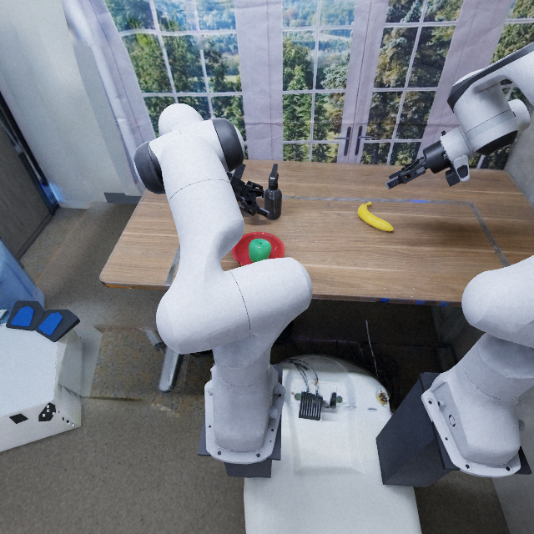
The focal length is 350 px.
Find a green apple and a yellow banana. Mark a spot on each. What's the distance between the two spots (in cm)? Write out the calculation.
Green apple: at (259, 245), depth ~ 103.0 cm
Yellow banana: at (369, 215), depth ~ 120.8 cm
Offset across the image ~ 39.4 cm
Depth offset = 120.8 - 103.0 = 17.8 cm
Distance = sqrt(offset across the image**2 + depth offset**2) = sqrt(39.4**2 + 17.8**2) = 43.2 cm
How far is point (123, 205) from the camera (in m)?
2.689
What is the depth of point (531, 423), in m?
1.248
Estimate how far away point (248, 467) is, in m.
1.046
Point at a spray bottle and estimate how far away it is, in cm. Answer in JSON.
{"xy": [274, 200], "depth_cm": 116.6}
